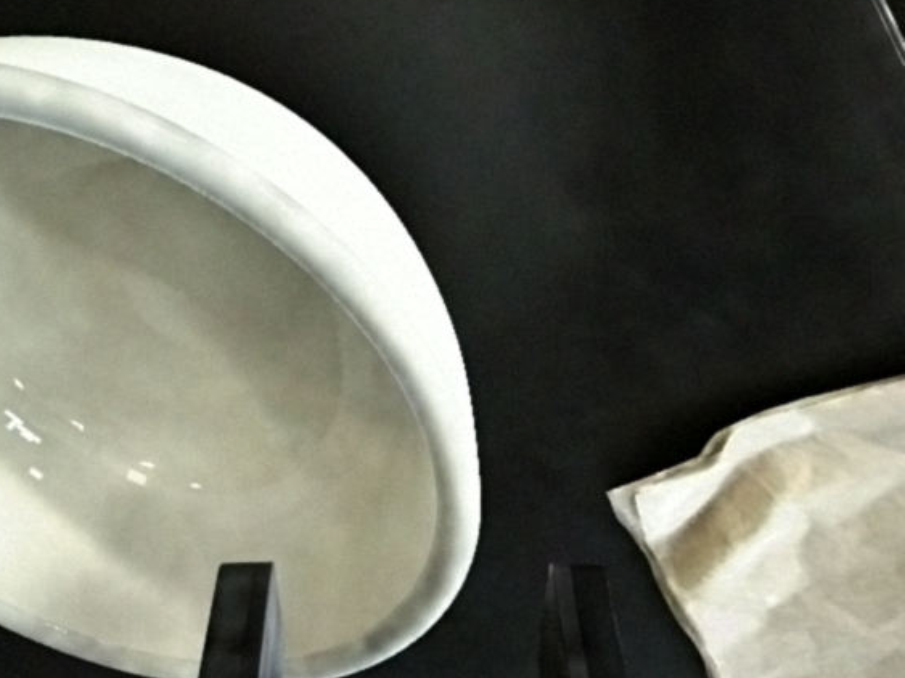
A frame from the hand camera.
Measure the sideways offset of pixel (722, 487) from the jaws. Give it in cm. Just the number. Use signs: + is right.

7.0

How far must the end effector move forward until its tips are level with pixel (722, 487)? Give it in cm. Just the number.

5.9

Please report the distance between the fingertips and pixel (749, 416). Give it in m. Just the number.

0.100

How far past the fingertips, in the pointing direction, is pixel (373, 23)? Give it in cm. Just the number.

8.1

